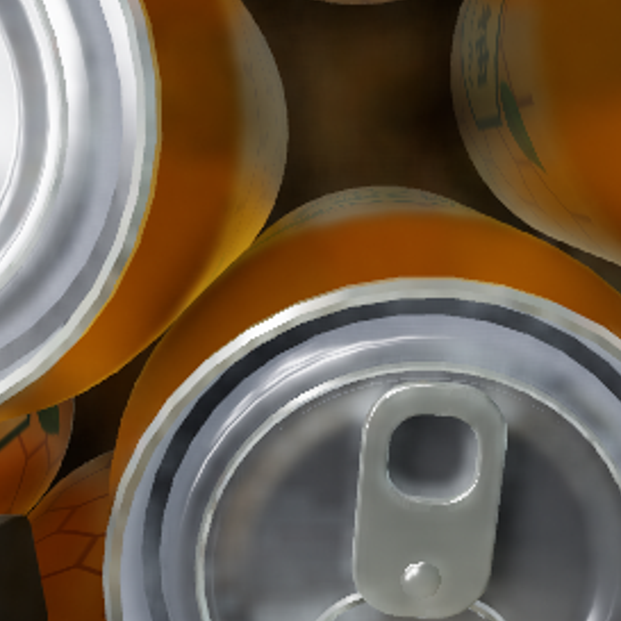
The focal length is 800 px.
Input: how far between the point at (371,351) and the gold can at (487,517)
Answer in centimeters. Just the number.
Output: 1.9
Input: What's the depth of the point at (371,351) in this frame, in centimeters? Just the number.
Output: 6.9
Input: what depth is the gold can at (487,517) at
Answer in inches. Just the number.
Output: 2.8
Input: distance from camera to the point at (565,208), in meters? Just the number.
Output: 0.095
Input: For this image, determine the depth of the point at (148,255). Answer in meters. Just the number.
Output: 0.073
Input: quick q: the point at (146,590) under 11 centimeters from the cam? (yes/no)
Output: Yes.
